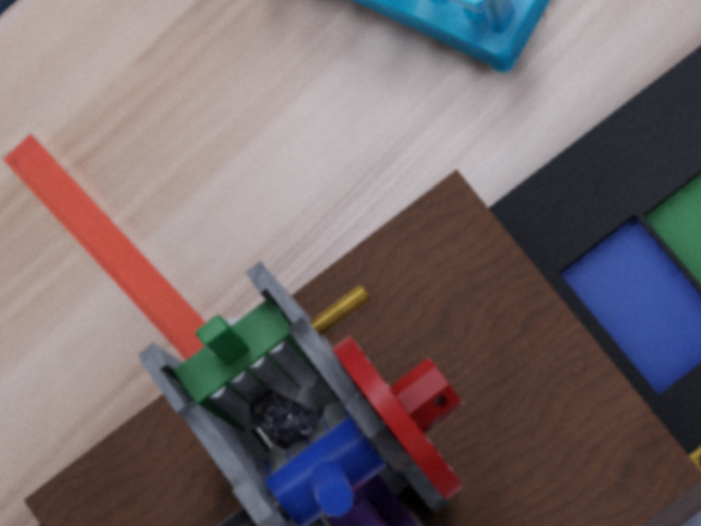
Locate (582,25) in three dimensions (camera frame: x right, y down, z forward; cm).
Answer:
(11.7, -12.0, 102.4)

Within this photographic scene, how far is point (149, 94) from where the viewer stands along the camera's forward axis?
1.060 metres

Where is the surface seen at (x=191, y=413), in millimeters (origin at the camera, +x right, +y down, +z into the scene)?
(-64, 61, 818)

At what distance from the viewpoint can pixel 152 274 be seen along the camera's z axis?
1.032 meters

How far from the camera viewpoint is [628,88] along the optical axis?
101.0 centimetres

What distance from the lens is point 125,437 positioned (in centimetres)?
92.8

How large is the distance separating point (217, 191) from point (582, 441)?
0.833 feet

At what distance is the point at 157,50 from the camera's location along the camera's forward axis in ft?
3.497

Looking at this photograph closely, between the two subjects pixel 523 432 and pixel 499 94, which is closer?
pixel 523 432

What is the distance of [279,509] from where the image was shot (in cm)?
80.9

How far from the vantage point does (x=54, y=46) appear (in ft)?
3.538

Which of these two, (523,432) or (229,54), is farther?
(229,54)

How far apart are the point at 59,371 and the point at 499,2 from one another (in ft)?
0.946

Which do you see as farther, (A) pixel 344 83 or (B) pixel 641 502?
(A) pixel 344 83

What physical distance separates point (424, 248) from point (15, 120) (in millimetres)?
265

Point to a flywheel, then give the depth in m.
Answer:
(418, 392), 0.806 m

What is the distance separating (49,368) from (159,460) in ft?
0.429

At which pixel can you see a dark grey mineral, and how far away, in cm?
(277, 423), 83.8 cm

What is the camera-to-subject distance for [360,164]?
1.027 meters
